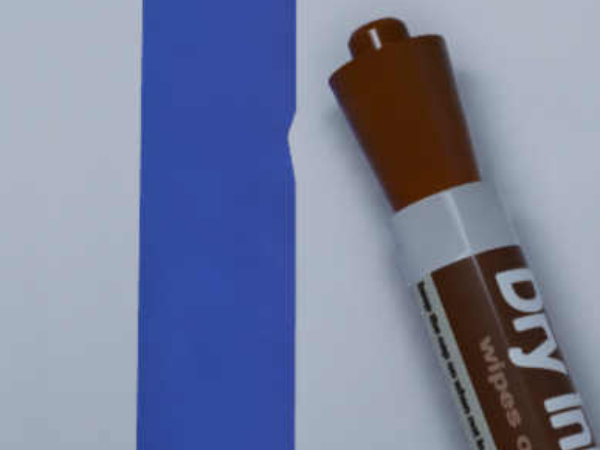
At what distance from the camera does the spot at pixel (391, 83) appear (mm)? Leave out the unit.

424

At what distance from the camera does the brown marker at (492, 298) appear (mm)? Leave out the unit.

417

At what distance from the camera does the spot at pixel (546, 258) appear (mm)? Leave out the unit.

436

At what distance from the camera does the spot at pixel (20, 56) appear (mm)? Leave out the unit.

447

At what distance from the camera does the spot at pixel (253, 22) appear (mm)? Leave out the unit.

446

